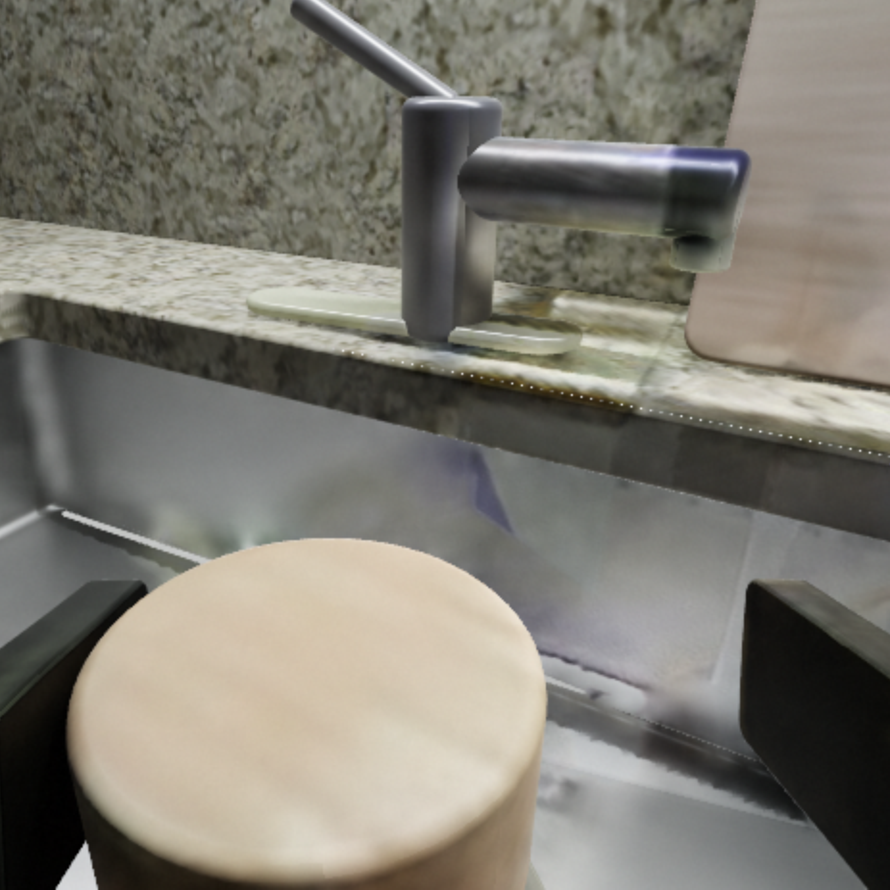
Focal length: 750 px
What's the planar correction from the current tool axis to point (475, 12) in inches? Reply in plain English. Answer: Shift it 1.5 in right and 9.3 in up.
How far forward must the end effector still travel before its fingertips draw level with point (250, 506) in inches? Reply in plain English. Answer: 13.8 in ahead.
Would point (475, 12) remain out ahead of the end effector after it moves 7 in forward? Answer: Yep.
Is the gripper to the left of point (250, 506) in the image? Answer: Nope.
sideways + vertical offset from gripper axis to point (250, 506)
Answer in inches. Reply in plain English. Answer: Shift 3.9 in left and 2.5 in down.
